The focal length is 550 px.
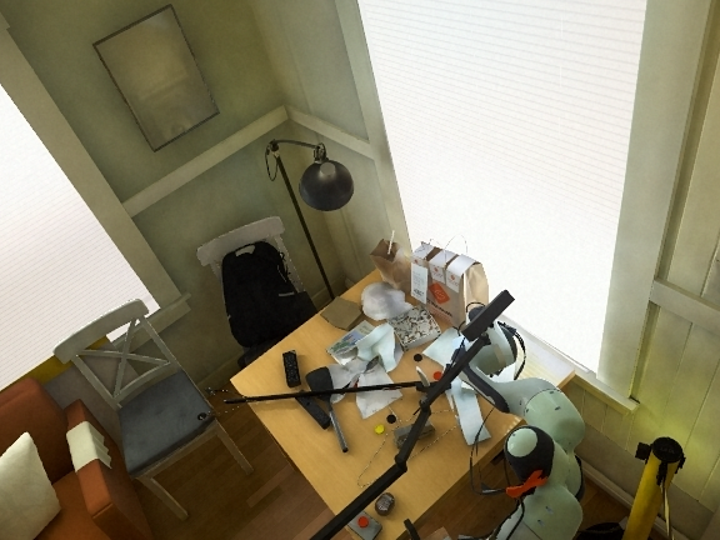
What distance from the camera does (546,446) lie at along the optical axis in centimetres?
116.2

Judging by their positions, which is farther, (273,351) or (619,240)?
(273,351)

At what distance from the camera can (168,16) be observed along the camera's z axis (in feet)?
6.808

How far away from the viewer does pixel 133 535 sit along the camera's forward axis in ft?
6.888

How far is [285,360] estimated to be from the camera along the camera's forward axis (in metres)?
2.146

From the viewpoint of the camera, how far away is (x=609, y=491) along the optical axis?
2288mm

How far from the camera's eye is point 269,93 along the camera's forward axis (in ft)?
8.255

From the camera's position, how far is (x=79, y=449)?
7.170ft

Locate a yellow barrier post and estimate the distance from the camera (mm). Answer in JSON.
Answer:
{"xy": [649, 504], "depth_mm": 1552}

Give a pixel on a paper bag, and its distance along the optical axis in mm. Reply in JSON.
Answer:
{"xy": [443, 288], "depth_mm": 2031}

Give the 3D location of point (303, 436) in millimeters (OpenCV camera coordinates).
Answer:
(-201, 585, 1925)

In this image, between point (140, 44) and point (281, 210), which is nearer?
point (140, 44)

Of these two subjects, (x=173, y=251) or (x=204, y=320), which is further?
(x=204, y=320)

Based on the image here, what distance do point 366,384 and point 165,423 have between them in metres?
1.002

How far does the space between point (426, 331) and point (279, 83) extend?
4.343 ft

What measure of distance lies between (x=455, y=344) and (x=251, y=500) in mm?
1489

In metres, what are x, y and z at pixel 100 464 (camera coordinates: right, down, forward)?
(-1.033, 0.774, 2.130)

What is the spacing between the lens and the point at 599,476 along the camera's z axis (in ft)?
7.530

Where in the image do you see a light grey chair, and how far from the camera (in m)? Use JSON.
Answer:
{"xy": [86, 333], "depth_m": 2.361}

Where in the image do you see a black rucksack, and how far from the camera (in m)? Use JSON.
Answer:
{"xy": [254, 284], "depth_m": 2.552}

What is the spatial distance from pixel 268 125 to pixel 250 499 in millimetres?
1775
